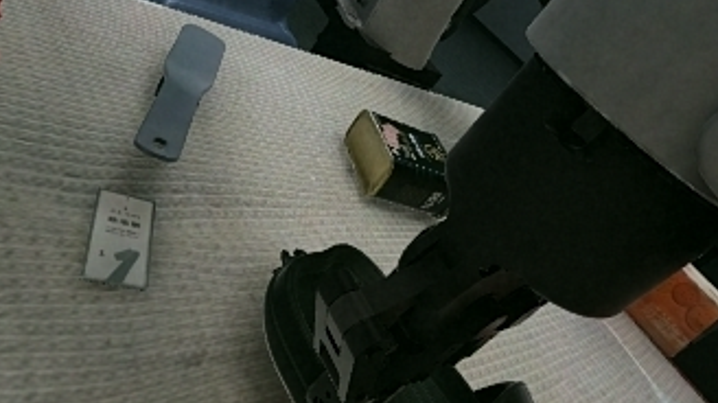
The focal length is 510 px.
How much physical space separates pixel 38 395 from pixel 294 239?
18.9 centimetres

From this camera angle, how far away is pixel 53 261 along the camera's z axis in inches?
9.97

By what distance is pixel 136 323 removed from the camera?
0.843 ft

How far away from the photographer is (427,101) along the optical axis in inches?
30.79

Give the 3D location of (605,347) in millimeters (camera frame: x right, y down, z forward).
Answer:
(252, 149, 540)

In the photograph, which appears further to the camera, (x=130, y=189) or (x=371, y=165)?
(x=371, y=165)

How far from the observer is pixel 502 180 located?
14.3cm

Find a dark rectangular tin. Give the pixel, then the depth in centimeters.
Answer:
(392, 158), 44.9 centimeters

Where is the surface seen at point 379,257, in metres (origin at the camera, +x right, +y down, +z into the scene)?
(0.015, 0.045, 0.419)

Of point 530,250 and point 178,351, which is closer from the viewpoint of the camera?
point 530,250

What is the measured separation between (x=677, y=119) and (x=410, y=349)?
118 millimetres

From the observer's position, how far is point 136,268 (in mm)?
276

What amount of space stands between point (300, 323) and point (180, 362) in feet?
0.208

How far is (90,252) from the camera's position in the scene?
265mm

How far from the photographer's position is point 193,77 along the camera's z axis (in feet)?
1.256

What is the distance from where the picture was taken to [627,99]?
4.56 inches

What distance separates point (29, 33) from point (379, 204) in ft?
1.007

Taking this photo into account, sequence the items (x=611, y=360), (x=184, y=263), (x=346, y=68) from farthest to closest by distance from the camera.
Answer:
(x=346, y=68) > (x=611, y=360) > (x=184, y=263)

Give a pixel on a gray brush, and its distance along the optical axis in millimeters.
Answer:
[200,75], 392 millimeters
